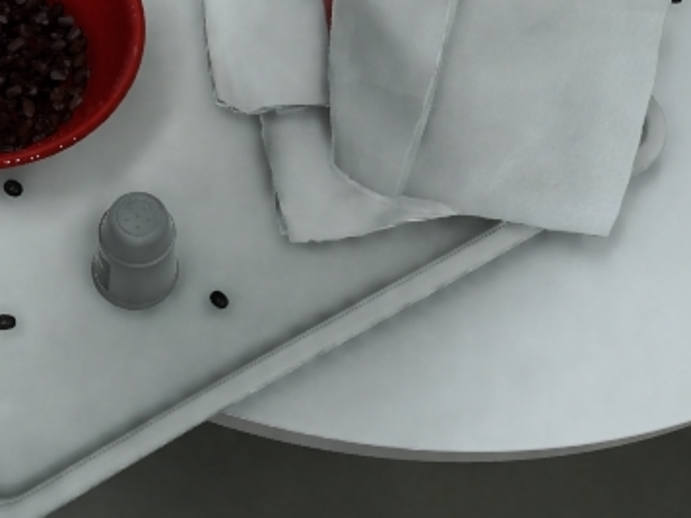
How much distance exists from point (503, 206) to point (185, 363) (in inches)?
7.50

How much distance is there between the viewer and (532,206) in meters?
0.653

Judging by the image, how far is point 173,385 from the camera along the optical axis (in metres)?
0.616

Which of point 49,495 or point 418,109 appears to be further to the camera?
point 418,109

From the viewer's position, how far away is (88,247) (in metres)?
0.635

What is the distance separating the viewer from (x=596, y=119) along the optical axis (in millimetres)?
658

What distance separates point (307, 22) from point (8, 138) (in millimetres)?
178

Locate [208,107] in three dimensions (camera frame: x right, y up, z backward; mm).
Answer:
(-77, 86, -677)

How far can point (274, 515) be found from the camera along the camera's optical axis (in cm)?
132.9

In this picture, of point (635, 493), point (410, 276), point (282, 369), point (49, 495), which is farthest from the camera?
point (635, 493)

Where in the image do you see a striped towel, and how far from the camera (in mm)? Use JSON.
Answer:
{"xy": [257, 33], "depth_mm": 682}

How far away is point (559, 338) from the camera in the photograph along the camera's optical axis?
26.32 inches

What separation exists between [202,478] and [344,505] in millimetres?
160

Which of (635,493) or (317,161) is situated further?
(635,493)

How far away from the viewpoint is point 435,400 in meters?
0.642

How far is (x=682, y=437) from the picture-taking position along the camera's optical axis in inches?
57.01

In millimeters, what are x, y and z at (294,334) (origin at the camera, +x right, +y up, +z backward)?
(-27, -40, -635)

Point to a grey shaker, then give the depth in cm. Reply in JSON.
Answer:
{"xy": [127, 278], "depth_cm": 59.2}

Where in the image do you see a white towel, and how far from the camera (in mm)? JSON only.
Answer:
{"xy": [548, 115], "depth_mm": 653}

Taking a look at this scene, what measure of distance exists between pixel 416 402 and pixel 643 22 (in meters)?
0.252
